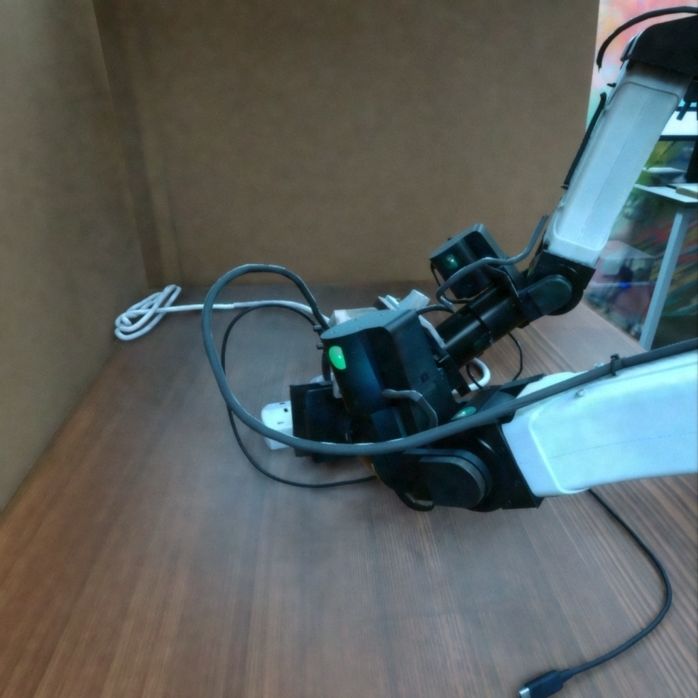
The segment joining the spot at <421, 541> and the black charger cable seen at <664, 610> has a length of 18.7 cm.
As the crow flies, the spot at <247, 583> to the spot at <342, 174> is 73.7 cm.
The picture puts the black charger cable seen at <664, 610> at a depth of 39.2 cm.
The 3D distance between the spot at <337, 259> and the spot at <401, 660> comes to 76.5 cm.
In this photo, of the spot at <247, 583> and the spot at <337, 259>, the more distant one is the spot at <337, 259>.
Measured from the camera, the spot at <421, 541> sits behind the spot at <401, 660> by 9.3 cm.
The estimated distance from the spot at <175, 271> to the spot at <48, 543> is 62.8 cm.
Comparing how far the spot at <48, 543> and the spot at <175, 271> are from the camera, the nearer is the spot at <48, 543>.
